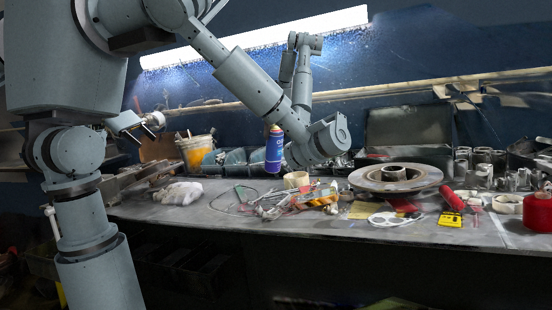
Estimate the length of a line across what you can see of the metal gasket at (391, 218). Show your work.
Actual size ≈ 11.9 cm
Endpoints: (367, 218), (417, 218)
Size in pixels = 417 - 367 = 50 px
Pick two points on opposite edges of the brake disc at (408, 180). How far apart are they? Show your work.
Actual size ≈ 24.7 cm
Endpoints: (348, 180), (441, 180)
Size in pixels = 441 - 348 = 93 px
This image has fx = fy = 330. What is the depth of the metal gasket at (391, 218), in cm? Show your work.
Distance = focal length · actual size / size in pixels = 330 · 11.9 / 50 = 78.5 cm
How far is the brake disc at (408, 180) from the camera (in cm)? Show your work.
Distance = focal length · actual size / size in pixels = 330 · 24.7 / 93 = 87.6 cm
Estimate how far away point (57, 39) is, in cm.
66.1
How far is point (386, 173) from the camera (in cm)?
95.1
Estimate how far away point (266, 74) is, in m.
0.623
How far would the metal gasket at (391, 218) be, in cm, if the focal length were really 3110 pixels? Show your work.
Distance = focal length · actual size / size in pixels = 3110 · 11.9 / 50 = 740.2 cm
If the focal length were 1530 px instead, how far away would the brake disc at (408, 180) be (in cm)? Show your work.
Distance = focal length · actual size / size in pixels = 1530 · 24.7 / 93 = 406.4 cm
